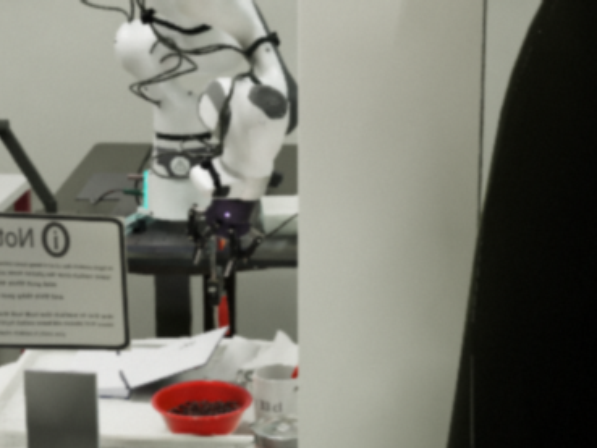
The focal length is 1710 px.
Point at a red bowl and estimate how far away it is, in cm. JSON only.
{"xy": [220, 392], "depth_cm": 281.7}
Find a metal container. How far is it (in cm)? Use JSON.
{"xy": [275, 443], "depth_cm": 250.6}
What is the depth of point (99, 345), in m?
1.57
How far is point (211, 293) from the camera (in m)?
3.22
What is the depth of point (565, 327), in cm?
152.3
